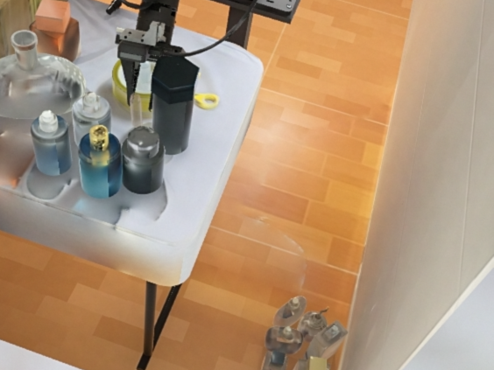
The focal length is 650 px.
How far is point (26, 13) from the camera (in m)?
1.080
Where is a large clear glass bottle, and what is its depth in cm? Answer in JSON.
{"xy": [39, 77], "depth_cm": 97.2}
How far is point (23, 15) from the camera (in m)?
1.071
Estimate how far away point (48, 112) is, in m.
0.903
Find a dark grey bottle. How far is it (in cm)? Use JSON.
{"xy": [168, 131], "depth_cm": 97.1}
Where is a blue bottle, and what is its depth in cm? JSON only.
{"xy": [107, 168], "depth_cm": 90.1}
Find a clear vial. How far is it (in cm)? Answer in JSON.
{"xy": [136, 101], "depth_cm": 97.8}
